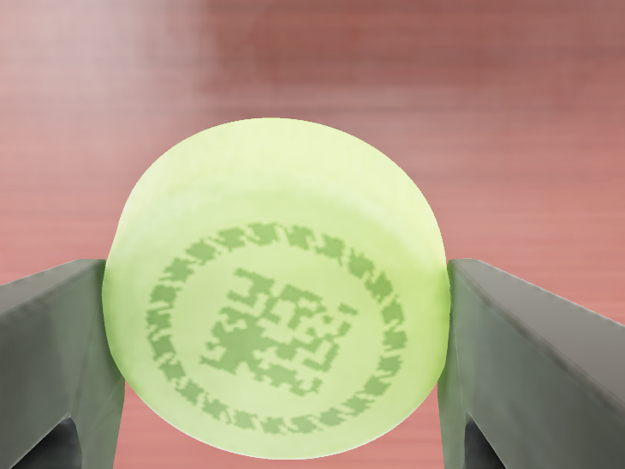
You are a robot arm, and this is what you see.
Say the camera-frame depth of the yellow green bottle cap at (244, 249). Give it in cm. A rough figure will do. 7 cm
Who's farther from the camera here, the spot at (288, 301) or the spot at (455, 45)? The spot at (455, 45)
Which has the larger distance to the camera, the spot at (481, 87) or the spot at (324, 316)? The spot at (481, 87)
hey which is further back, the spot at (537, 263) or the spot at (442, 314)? The spot at (537, 263)
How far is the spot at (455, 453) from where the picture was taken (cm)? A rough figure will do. 7 cm
